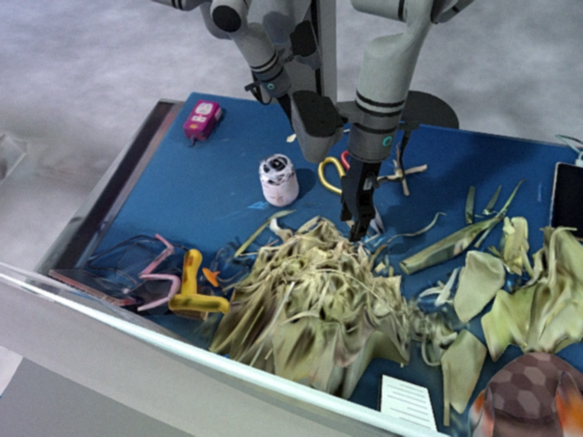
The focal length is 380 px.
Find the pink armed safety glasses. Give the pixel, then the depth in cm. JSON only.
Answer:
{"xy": [141, 254], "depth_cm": 71.5}

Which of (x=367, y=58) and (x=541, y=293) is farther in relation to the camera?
(x=541, y=293)

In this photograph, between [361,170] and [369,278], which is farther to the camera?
[369,278]

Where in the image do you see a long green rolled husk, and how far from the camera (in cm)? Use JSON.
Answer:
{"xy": [433, 252], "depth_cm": 66.6}

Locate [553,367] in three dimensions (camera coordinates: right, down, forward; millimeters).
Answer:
(362, 206, 523)

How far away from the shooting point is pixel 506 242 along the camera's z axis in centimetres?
68.1

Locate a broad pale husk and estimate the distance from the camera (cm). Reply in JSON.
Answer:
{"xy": [489, 272], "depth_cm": 65.0}

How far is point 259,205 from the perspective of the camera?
79.1 cm

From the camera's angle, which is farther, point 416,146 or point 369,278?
point 416,146

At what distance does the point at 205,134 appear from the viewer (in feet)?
2.919

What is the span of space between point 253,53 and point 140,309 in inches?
18.68

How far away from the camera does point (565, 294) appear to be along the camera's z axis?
1.868ft

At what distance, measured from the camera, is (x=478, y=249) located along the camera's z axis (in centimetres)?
68.7

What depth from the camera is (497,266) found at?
0.657 m

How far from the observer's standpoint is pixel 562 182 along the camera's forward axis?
0.726 meters

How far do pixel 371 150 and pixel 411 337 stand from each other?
333 millimetres

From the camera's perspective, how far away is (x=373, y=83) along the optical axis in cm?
40.4

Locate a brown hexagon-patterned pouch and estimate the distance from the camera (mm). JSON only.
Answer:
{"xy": [532, 387], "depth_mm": 499}

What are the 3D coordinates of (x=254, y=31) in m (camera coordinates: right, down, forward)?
(-0.061, -0.312, 0.630)

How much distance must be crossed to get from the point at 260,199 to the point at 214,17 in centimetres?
34.8

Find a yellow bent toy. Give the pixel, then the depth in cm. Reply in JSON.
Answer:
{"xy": [215, 304], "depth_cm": 62.8}

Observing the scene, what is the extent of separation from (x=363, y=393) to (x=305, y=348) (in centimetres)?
11.6
